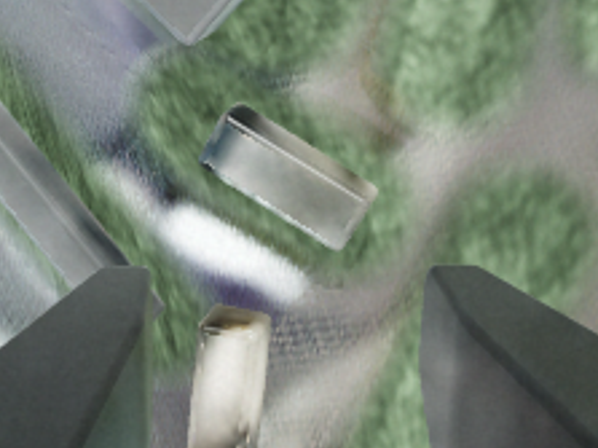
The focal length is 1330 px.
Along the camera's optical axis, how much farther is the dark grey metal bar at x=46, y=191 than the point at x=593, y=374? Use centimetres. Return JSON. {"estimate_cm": 10.3}
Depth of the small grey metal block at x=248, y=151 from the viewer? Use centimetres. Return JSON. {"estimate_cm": 17.8}
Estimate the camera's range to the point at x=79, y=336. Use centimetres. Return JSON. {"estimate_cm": 8.9}
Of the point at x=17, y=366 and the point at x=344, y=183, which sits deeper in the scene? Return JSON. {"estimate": "point at x=344, y=183"}
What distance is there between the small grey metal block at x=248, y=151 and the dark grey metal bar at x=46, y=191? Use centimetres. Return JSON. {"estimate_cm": 3.1}
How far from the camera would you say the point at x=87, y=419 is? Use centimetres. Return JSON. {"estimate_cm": 7.6}
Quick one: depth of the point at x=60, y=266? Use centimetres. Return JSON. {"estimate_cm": 19.0}
